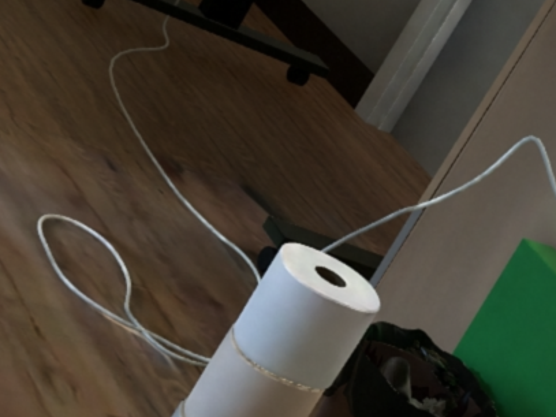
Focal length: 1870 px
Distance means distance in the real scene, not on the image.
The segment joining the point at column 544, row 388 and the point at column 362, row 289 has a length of 1.0 feet.
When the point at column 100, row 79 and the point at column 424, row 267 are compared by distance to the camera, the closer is the point at column 424, row 267.
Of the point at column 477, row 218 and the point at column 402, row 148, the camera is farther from the point at column 402, row 148.
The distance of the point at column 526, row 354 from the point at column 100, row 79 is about 4.4 feet.
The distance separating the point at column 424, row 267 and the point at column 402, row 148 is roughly 4.9 feet.
